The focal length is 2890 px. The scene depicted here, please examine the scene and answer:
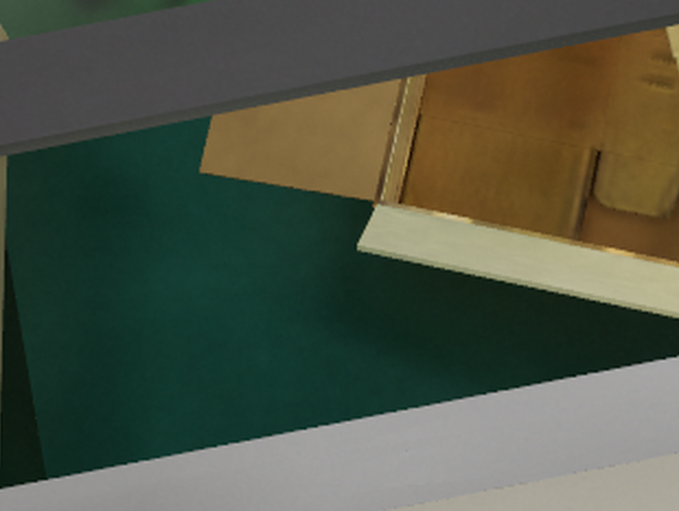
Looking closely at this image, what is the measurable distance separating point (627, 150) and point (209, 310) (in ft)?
1.30

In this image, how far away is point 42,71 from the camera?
5.459ft

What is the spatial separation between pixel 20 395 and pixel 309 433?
0.60m

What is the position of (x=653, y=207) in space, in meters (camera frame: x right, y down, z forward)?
(0.278, -0.043, 2.545)

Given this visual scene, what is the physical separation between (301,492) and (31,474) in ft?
1.92

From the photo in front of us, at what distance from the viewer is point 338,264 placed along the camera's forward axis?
2564mm

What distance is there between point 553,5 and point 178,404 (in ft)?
3.19

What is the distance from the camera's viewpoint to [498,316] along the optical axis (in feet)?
8.36

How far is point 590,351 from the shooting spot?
8.333 ft

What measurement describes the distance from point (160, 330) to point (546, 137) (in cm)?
38.2

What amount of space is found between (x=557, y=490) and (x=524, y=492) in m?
0.02

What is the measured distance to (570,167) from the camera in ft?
8.38

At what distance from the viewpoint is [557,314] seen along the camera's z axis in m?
2.55

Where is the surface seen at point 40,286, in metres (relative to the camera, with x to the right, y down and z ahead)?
(-0.266, 0.027, 2.574)

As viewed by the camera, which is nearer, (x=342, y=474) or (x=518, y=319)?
(x=342, y=474)

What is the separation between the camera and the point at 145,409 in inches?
100.46

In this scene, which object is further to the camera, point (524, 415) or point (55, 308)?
point (55, 308)

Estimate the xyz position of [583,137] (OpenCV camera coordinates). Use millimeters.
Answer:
(217, -105, 2559)

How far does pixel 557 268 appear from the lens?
223.4 centimetres

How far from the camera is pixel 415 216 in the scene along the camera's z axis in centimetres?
232.7
